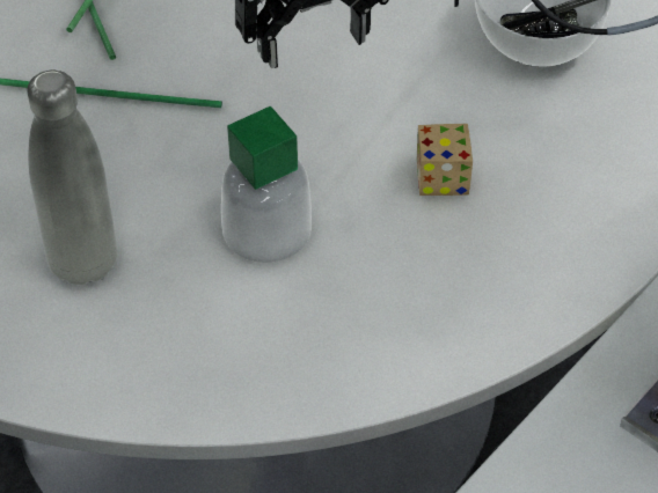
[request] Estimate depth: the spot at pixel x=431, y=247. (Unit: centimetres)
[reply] I'd say 167 centimetres.
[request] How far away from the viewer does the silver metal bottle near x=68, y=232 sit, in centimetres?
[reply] 157 centimetres, roughly.
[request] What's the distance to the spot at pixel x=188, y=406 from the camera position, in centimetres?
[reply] About 155 centimetres.
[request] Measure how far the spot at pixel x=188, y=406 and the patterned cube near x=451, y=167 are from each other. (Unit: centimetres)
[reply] My estimate is 37 centimetres.
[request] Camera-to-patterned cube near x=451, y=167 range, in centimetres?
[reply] 168 centimetres.
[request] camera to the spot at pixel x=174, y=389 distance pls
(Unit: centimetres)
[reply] That's 156 centimetres.
